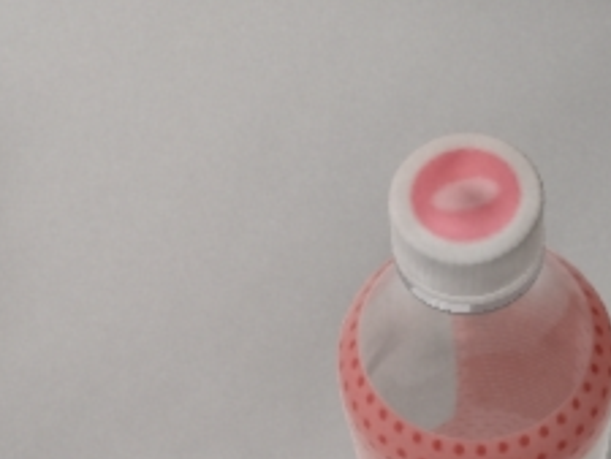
[request] What's the distance to point [278, 340] from the camera position?
[reply] From where the picture was taken, point [278, 340] is about 0.577 metres away.
[request] What's the camera's distance to the red bottle at pixel [465, 381]?
[reply] The estimated depth of the red bottle at pixel [465, 381] from the camera is 0.376 metres.
[request] Find the distance between point [577, 39] and the camera.
[reply] Point [577, 39] is at a depth of 0.622 metres.
